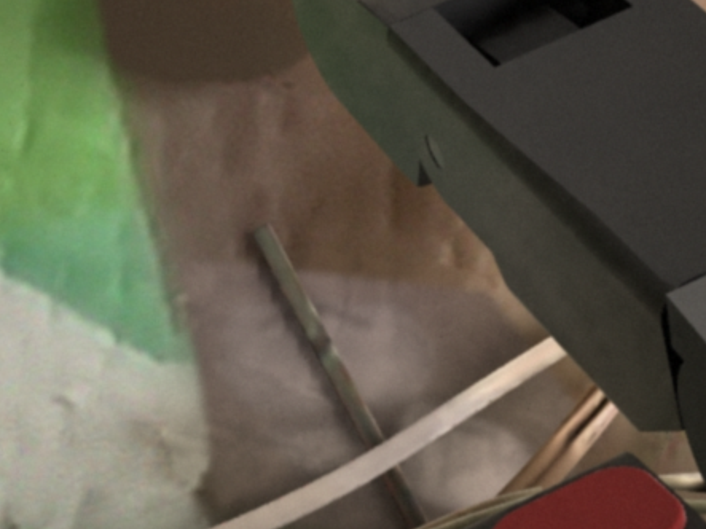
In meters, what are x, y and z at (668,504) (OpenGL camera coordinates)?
(0.059, -0.045, -0.528)

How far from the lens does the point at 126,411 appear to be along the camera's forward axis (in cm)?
61.3

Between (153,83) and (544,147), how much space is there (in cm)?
26.0

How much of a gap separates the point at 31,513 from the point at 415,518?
82mm

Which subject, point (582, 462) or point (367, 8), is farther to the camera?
point (582, 462)

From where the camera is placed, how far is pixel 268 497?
605mm

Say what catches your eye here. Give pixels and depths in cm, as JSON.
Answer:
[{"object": "thin grey-green stick", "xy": [322, 348], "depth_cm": 61.6}]

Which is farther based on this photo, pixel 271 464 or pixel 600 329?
pixel 271 464

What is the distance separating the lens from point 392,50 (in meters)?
0.434

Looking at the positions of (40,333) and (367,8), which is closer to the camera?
(367,8)

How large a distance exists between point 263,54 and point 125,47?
1.27 inches

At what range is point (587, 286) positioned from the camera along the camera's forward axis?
1.281 ft

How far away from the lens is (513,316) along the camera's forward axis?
62.1cm

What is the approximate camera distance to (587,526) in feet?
1.738

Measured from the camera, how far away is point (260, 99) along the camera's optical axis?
64.5cm

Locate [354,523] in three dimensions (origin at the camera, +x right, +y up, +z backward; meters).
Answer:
(0.000, -0.055, -0.602)

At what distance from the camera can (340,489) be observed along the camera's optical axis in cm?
59.3

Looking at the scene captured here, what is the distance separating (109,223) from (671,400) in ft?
0.902
